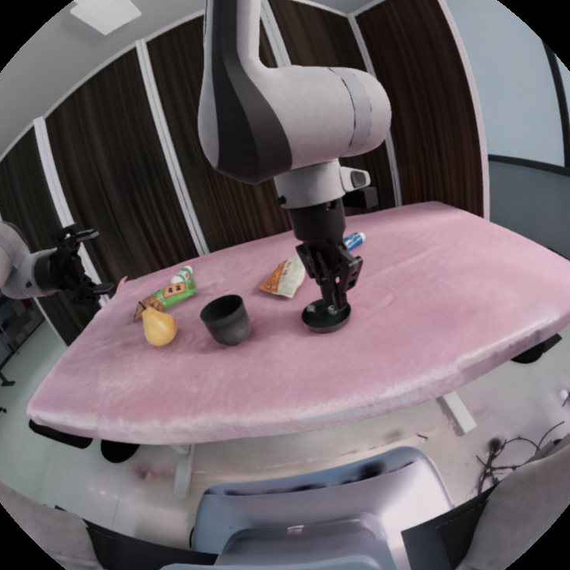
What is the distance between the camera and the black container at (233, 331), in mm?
371
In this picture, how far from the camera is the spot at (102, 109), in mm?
647
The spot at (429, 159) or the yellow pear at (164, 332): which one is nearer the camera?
yellow pear at (164, 332)
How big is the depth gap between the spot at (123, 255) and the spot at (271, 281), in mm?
429
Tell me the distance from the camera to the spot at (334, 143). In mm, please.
174
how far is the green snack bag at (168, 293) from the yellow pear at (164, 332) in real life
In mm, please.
197
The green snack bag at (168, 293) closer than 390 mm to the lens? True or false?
false
